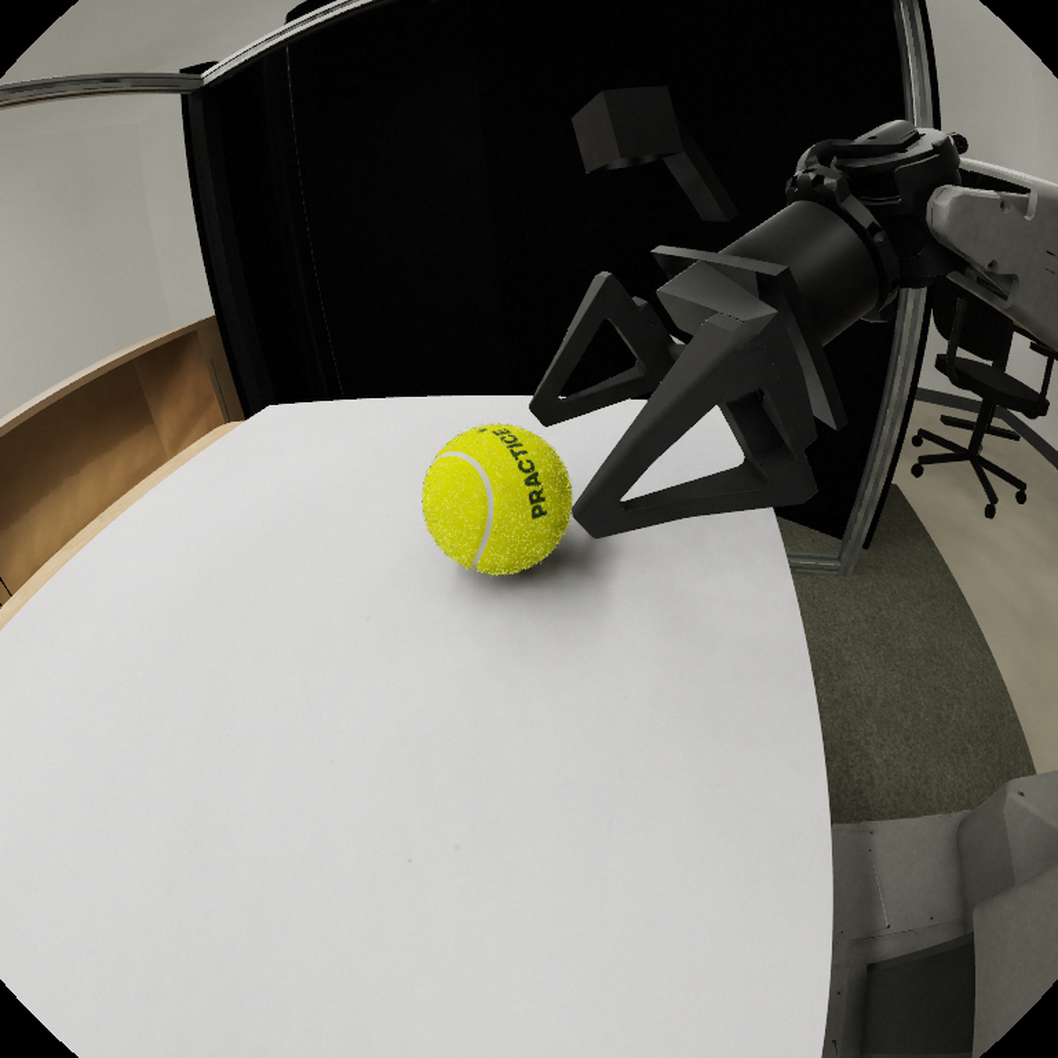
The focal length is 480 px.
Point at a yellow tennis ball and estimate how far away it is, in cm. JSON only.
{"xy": [507, 492], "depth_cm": 17.9}
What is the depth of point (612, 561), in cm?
22.1
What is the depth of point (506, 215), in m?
1.01
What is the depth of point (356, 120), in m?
0.88
